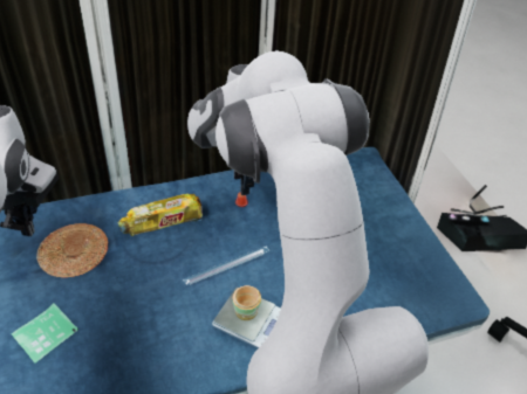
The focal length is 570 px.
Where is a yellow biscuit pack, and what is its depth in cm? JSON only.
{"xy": [190, 207], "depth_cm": 137.9}
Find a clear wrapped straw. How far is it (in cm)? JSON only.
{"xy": [259, 253], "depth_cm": 132.9}
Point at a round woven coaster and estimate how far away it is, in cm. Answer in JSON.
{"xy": [79, 254], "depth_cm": 129.6}
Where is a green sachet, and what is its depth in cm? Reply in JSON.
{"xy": [56, 320], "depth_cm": 116.2}
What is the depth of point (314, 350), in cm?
69.8
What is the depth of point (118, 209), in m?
1.418
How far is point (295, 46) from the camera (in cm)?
158.9
